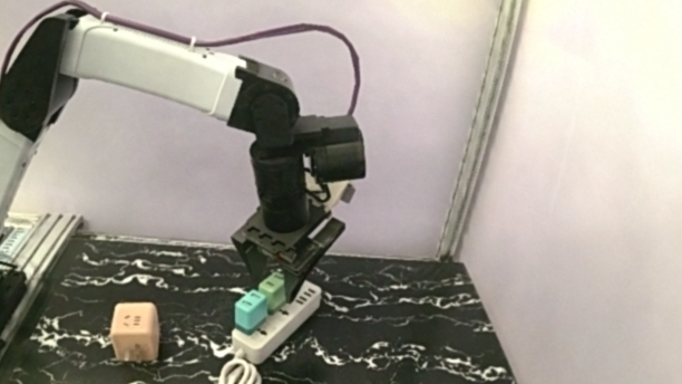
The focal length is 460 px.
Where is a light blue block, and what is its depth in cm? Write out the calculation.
Location: (251, 305)
Opposite edges: (251, 290), (251, 334)
Span in the image = 334 - 290 = 44 px
True span ≈ 5.8 cm
Depth = focal length * true span / span in the image = 460 * 5.8 / 44 = 60.6 cm
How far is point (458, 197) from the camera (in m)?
0.816
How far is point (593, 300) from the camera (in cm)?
48.4
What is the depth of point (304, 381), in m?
0.574
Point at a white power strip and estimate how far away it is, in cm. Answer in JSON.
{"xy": [288, 323], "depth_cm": 61.6}
